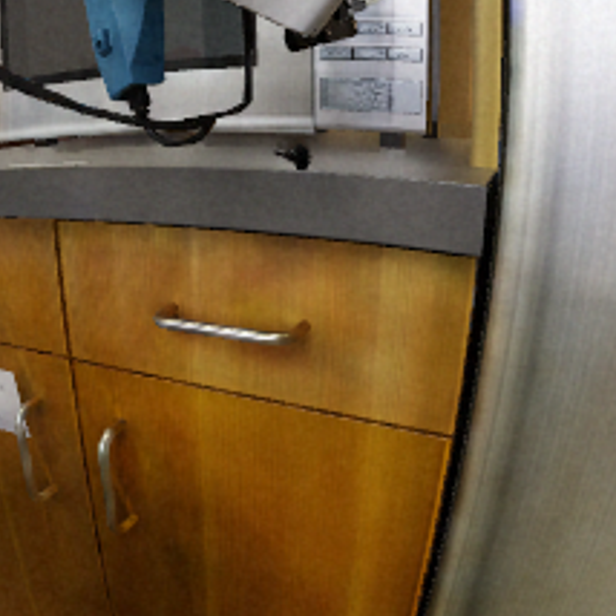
Q1. Using depth, how far is the spot at (x=50, y=125) from the spot at (x=30, y=179)? Answer in mm.
A1. 208

Q2. Hey, which is nearer the camera, the spot at (x=30, y=179) or the spot at (x=548, y=87)?
A2. spot at (x=548, y=87)

Q3. At what distance from the camera does the spot at (x=459, y=528) appear? Answer in mm.
A3. 167

Q4. From the camera, how far is the spot at (x=306, y=381)? Answer in mm.
A4. 404

